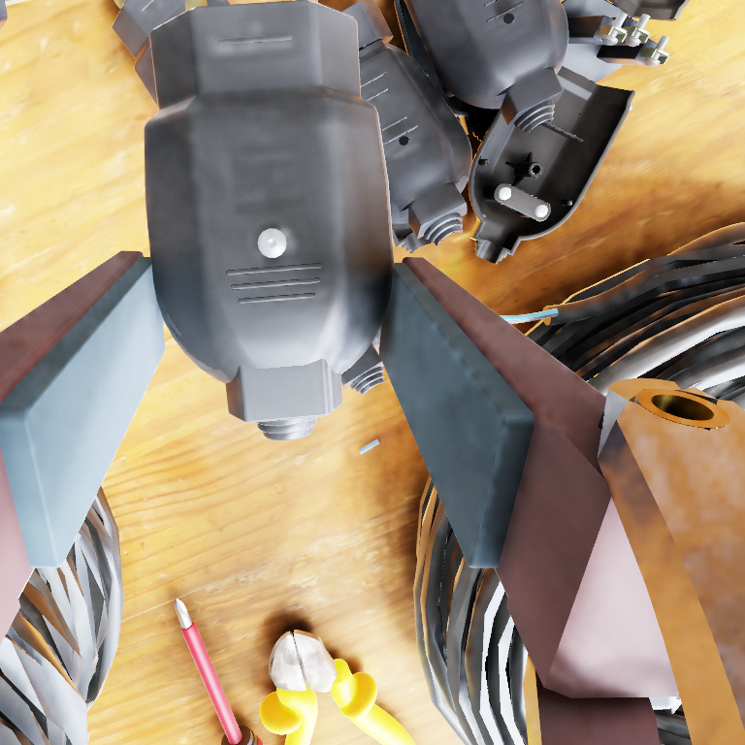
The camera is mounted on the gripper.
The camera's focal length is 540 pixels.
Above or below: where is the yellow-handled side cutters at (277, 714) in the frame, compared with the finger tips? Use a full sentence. The yellow-handled side cutters at (277, 714) appears below the finger tips in the frame.
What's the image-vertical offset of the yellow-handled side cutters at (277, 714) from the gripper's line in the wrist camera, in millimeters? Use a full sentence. The up/down offset of the yellow-handled side cutters from the tool axis, in the end effector's frame, is 261 mm down.
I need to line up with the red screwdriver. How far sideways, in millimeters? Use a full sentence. The TCP must translate sideways to align with the red screwdriver, by 33 mm to the left.
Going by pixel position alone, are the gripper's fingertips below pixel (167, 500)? No.
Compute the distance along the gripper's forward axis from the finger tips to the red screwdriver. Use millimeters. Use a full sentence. The fingertips would come level with the red screwdriver after a forward move of 83 mm.
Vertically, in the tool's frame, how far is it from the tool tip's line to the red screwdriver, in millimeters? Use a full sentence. The TCP, moving up or down in the tool frame to center on the red screwdriver, needs to go 260 mm down.
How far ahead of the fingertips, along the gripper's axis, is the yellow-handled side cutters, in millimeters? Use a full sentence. The forward distance from the fingertips along the gripper's axis to the yellow-handled side cutters is 80 mm.
